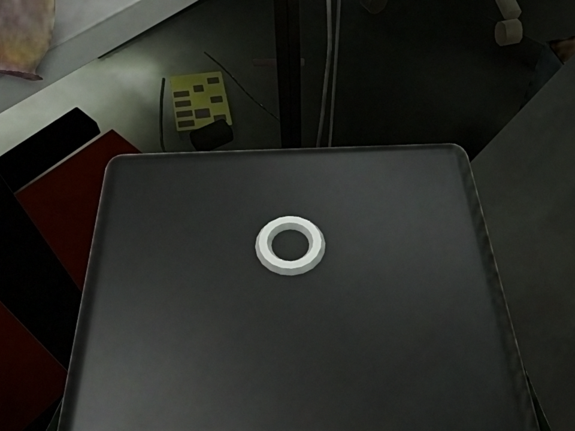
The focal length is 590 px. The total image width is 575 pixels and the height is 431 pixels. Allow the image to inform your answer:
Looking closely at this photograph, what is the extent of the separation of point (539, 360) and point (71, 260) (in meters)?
1.025

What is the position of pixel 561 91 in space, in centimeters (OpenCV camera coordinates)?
(12.5, -5.7, 26.4)

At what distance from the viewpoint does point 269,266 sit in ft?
0.351

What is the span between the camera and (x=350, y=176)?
11.8 centimetres

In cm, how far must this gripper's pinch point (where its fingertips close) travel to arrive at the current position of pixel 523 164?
15.1

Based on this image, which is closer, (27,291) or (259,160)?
(259,160)

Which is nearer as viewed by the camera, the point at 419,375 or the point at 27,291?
the point at 419,375

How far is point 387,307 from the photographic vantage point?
0.334 ft

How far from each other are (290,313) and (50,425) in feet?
0.156

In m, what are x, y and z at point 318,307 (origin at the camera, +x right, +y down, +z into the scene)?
(0.005, 0.016, 0.102)

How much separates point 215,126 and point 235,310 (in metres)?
1.148

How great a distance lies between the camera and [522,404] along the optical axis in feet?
0.301

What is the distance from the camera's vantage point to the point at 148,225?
0.373 feet

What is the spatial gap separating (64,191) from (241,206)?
1.159 meters

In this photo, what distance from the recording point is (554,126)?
0.826 feet

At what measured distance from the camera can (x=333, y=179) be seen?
0.388ft

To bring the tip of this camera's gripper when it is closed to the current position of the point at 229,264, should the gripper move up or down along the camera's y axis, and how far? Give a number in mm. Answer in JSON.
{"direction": "up", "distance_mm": 24}

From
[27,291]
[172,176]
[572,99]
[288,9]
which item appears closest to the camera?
[172,176]

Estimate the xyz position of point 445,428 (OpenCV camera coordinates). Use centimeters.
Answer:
(2.4, 3.3, 9.0)

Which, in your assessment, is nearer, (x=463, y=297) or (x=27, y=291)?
(x=463, y=297)

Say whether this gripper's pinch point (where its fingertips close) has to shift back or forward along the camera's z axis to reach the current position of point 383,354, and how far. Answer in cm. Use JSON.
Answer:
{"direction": "back", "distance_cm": 3.8}

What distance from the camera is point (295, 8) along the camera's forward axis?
0.711 metres

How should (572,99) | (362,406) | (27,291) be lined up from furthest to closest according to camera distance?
(27,291), (572,99), (362,406)

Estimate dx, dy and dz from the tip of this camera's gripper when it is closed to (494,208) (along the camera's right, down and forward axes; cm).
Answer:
(7.7, -3.6, 9.3)

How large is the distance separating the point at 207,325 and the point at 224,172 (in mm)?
33

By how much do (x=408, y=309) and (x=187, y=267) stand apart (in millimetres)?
40

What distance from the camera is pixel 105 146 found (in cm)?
125.5
